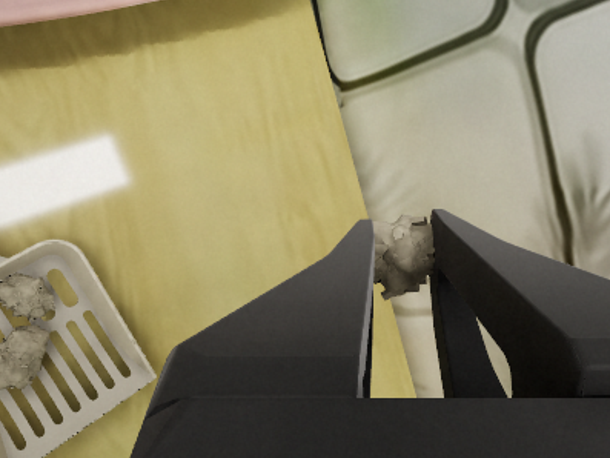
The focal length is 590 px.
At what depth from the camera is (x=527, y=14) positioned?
32.0 centimetres

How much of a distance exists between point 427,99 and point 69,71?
0.248 metres

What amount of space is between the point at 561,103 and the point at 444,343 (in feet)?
0.842

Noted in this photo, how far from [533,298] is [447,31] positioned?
0.352 meters

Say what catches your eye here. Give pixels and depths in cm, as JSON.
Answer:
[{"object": "grey litter clumps", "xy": [20, 355], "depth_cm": 36.9}]

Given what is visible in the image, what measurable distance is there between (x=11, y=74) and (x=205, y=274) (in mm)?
183

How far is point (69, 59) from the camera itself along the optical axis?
40.5 cm

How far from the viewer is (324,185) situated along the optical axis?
48.4 centimetres

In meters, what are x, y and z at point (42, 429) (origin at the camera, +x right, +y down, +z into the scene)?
(-0.165, 0.126, 0.397)

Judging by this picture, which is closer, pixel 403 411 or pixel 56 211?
pixel 403 411

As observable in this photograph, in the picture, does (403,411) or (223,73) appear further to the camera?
(223,73)

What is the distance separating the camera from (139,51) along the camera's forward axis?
42.4 centimetres

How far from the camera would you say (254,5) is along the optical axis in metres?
0.461

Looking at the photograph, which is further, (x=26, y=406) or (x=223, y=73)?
(x=223, y=73)

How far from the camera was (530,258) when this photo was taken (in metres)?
0.081

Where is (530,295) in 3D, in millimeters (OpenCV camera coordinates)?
(26, 8, 65)

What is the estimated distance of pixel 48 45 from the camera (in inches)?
15.75

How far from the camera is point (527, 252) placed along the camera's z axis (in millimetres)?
85
